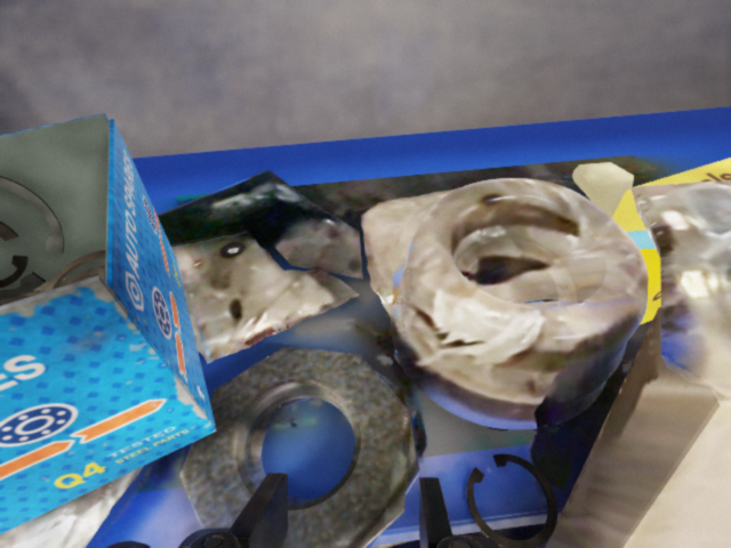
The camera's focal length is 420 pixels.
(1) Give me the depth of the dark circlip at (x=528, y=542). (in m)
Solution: Around 0.208 metres
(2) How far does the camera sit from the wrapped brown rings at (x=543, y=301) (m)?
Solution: Around 0.271 metres
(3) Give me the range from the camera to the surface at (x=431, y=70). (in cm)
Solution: Around 48.6 centimetres
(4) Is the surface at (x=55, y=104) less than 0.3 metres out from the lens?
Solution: No
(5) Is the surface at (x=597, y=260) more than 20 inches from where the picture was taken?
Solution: No
